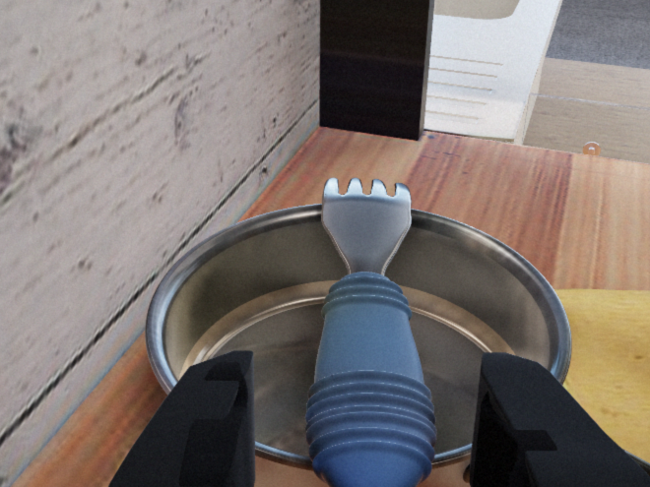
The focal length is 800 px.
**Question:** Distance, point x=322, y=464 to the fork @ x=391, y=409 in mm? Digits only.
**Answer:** 18

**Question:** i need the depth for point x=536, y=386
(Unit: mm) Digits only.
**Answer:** 130

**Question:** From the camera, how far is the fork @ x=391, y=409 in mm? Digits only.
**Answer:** 146

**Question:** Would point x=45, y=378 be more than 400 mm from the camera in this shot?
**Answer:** No.

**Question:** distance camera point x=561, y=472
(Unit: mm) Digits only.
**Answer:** 107

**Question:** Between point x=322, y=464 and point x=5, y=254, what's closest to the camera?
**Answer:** point x=322, y=464

